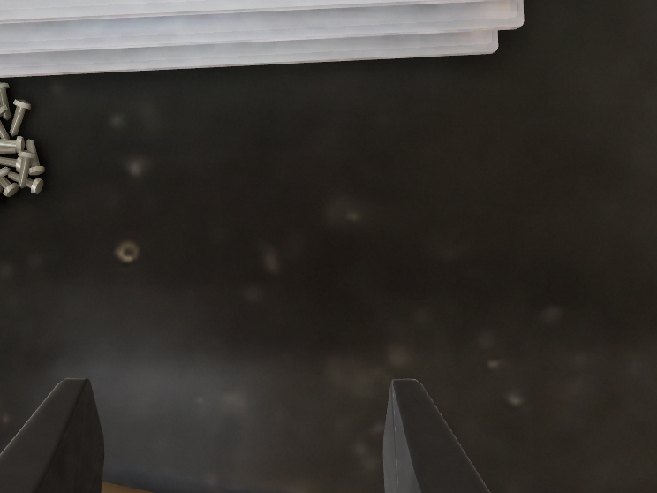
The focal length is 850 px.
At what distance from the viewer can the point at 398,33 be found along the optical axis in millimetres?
167

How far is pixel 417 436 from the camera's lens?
0.09 metres

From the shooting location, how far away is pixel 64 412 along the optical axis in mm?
88

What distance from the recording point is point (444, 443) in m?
0.09

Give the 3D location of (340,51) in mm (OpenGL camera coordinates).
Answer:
(3, 42, -184)

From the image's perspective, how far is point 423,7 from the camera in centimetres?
16.5

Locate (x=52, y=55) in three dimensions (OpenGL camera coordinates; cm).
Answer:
(-6.0, 4.2, -18.1)

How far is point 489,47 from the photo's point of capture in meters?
0.18

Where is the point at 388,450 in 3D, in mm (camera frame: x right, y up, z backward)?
(7, -24, -101)

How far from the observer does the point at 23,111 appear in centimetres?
20.8

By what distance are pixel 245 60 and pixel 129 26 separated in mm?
29

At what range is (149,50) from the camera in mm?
182

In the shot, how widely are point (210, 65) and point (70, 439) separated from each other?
0.372ft

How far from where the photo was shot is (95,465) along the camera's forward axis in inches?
3.94
